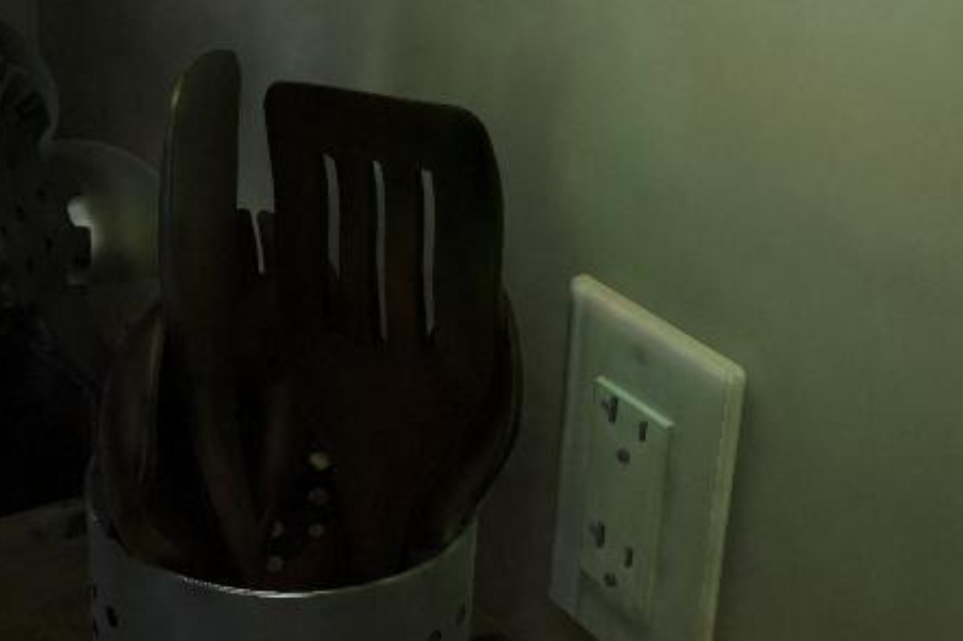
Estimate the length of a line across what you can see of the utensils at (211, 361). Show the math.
Real size ≈ 14.3 cm
Opposite edges: (192, 58), (222, 534)
Size in pixels = √((222 − 192)² + (534 − 58)²) = 477 px
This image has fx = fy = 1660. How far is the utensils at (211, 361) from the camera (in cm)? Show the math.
Depth = focal length × real size / size in pixels = 1660 × 14.3 / 477 = 49.8 cm
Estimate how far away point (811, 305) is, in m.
0.409
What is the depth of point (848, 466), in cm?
40.9
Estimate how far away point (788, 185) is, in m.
0.407
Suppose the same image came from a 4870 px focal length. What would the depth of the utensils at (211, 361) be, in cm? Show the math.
Depth = focal length × real size / size in pixels = 4870 × 14.3 / 477 = 146.0 cm
